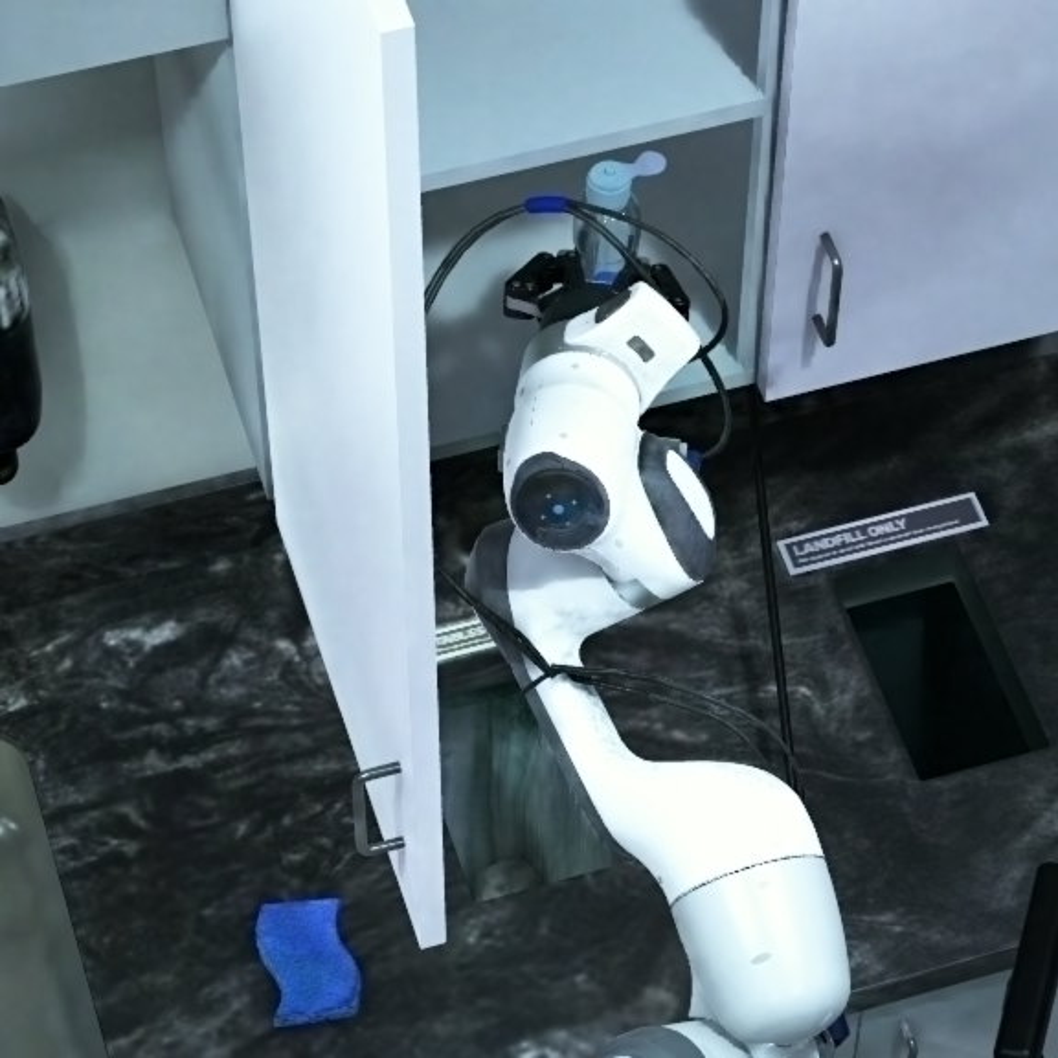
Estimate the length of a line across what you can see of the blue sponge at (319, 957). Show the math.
Physical size ~ 6.8 cm
Edges: (268, 968), (348, 951)
Size in the image = sqrt((348 - 268)**2 + (968 - 951)**2) = 82 px
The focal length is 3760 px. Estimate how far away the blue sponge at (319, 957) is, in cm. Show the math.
Depth = focal length * physical size / size in the image = 3760 * 6.8 / 82 = 311.8 cm
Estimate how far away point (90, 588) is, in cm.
340.9
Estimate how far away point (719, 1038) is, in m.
2.518
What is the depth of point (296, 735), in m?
3.325
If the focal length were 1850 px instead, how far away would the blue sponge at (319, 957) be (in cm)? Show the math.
Depth = focal length * physical size / size in the image = 1850 * 6.8 / 82 = 153.4 cm
